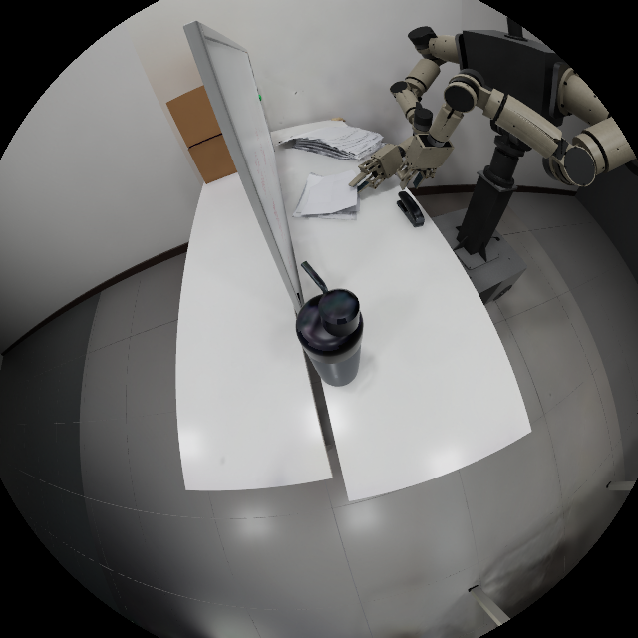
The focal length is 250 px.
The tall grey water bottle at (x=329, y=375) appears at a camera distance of 13.9 inches.
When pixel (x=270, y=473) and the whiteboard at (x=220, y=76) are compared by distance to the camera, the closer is the whiteboard at (x=220, y=76).
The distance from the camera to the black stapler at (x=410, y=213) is 22.9 inches.
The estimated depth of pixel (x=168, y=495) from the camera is 36.3 inches.
